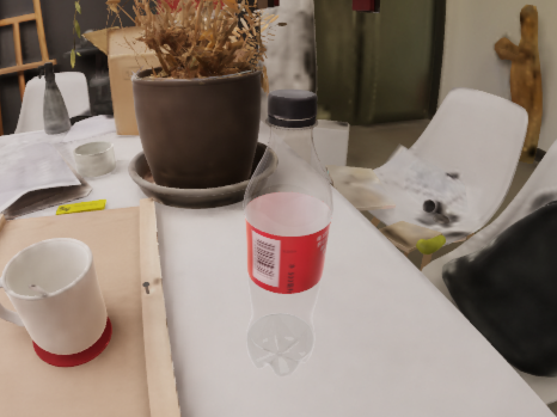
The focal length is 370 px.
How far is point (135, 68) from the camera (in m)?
0.85
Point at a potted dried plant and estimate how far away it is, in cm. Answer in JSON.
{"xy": [170, 104], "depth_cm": 52.3}
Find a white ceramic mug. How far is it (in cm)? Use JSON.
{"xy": [80, 294], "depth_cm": 28.1}
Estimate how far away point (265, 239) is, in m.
0.23
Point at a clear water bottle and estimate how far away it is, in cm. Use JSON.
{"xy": [293, 224], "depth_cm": 22.2}
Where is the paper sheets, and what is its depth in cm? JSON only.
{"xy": [18, 185], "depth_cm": 61.0}
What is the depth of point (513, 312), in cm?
51.3
